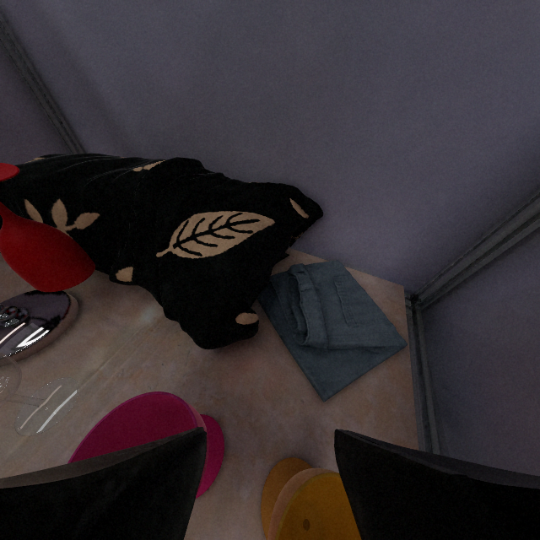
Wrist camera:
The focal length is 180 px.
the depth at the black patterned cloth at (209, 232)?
29.7 cm

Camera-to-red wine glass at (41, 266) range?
26.4 cm

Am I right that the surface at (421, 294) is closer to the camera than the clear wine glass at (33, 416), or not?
no

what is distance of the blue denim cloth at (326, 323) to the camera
35.6 cm

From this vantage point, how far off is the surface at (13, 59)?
49.1 cm

